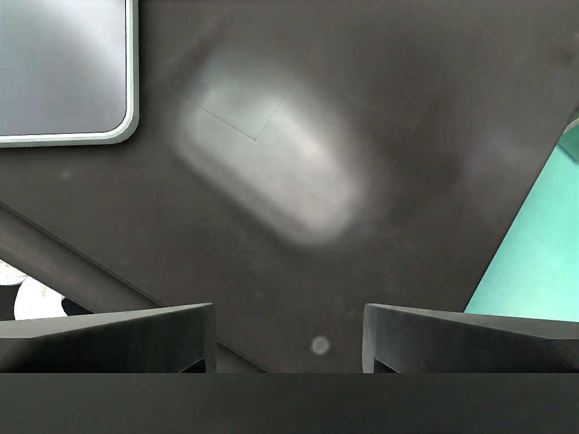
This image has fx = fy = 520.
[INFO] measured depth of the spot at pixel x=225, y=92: 18 centimetres
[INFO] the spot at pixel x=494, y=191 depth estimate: 18 centimetres
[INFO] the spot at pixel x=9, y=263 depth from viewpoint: 17 centimetres
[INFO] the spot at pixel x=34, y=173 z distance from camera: 17 centimetres
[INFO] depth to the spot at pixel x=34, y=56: 17 centimetres
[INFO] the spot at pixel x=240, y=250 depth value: 17 centimetres
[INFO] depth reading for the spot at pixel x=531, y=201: 25 centimetres
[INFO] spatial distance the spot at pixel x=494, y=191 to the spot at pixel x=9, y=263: 16 centimetres
